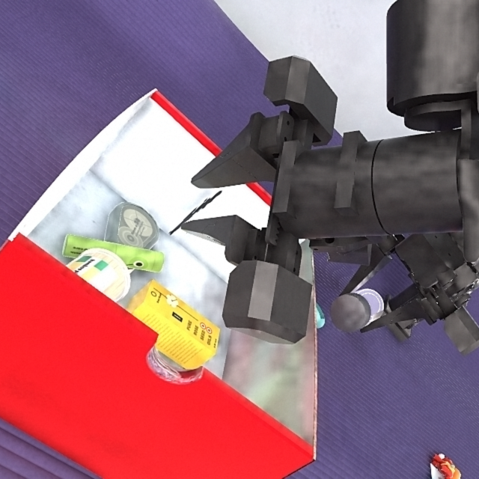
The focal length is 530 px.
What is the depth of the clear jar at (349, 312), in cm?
54.3
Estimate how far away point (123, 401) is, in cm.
28.8
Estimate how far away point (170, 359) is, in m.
0.425
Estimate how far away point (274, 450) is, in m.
0.304
